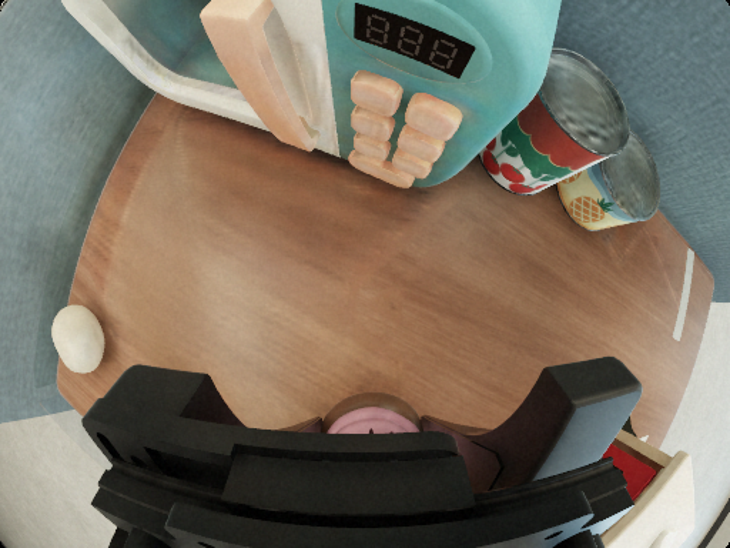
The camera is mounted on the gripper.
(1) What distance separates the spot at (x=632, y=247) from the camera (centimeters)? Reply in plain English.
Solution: The estimated depth of the spot at (x=632, y=247) from the camera is 18.9 centimetres.
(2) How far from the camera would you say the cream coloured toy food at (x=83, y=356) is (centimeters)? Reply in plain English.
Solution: The camera's distance to the cream coloured toy food at (x=83, y=356) comes out to 14.8 centimetres.
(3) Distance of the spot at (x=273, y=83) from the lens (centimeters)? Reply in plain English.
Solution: The camera is separated from the spot at (x=273, y=83) by 8.9 centimetres.
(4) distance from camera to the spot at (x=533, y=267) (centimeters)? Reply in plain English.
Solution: The spot at (x=533, y=267) is at a depth of 18.6 centimetres.
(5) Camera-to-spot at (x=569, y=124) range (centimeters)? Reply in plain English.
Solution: The spot at (x=569, y=124) appears at a camera distance of 11.0 centimetres.
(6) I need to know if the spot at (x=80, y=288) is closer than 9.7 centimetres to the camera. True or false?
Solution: false
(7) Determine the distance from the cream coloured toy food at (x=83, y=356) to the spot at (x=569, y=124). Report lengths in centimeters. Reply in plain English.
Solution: As the crow flies, the cream coloured toy food at (x=83, y=356) to the spot at (x=569, y=124) is 31.6 centimetres.
